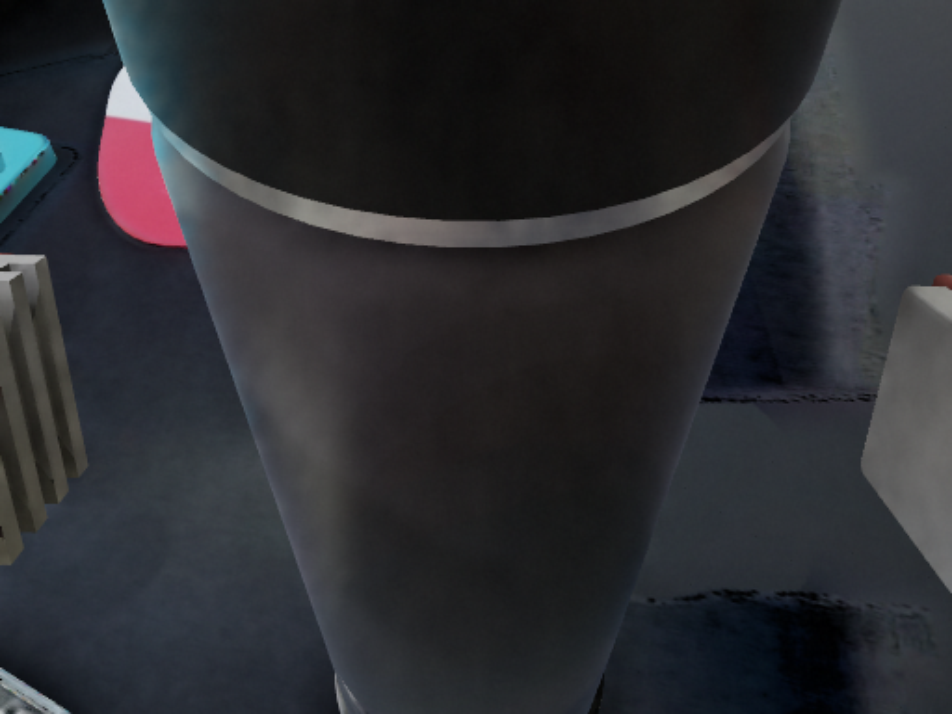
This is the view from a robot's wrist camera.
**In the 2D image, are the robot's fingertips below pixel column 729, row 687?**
No.

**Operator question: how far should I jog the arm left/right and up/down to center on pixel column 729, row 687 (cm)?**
4.8 cm right and 9.4 cm down, roughly.

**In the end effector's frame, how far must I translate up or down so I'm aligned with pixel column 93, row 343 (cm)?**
You'd move 5.6 cm down.

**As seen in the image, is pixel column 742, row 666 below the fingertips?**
Yes.

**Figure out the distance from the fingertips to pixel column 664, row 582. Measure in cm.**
About 12.0 cm from pixel column 664, row 582.

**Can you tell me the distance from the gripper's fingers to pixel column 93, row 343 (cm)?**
17.3 cm, roughly.

